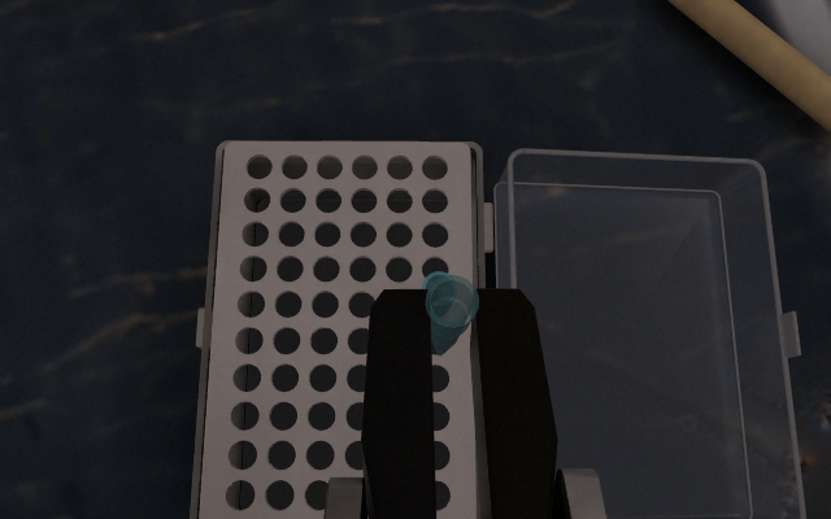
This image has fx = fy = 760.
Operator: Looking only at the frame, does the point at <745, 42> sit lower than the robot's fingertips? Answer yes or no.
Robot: No
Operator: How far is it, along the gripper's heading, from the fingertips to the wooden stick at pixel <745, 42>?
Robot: 17.1 cm
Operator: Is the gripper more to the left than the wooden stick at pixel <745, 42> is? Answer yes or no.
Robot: Yes
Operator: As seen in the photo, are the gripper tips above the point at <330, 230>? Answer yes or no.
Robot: No
